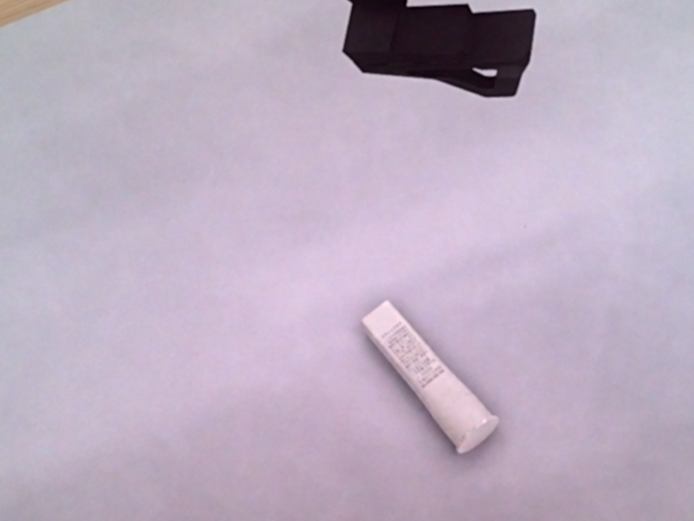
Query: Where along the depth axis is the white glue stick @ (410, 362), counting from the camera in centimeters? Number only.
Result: 55.9
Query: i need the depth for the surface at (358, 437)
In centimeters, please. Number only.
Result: 56.9
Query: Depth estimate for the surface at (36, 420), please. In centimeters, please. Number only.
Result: 60.1
